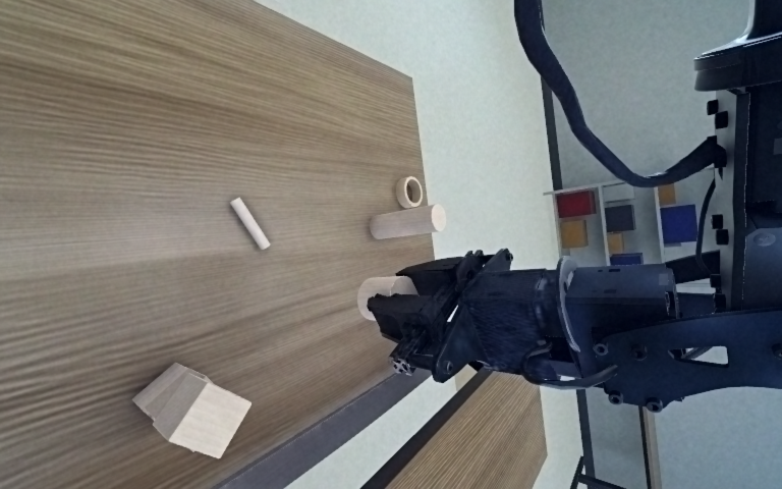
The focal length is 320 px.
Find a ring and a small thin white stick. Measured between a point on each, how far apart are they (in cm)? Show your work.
Ring: at (416, 202), depth: about 44.7 cm
Small thin white stick: at (254, 227), depth: about 27.3 cm
Offset in the image plane: about 15.9 cm
Depth offset = 44.7 - 27.3 = 17.4 cm
Distance = sqrt(offset in the image plane^2 + depth offset^2) = sqrt(15.9^2 + 17.4^2) = 23.6 cm
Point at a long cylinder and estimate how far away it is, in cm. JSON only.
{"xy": [427, 218], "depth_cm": 33.5}
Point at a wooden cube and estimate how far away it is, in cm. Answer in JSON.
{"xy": [148, 396], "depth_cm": 20.3}
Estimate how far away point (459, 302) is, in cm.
16.0
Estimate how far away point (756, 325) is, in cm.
9.0
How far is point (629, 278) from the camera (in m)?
0.12
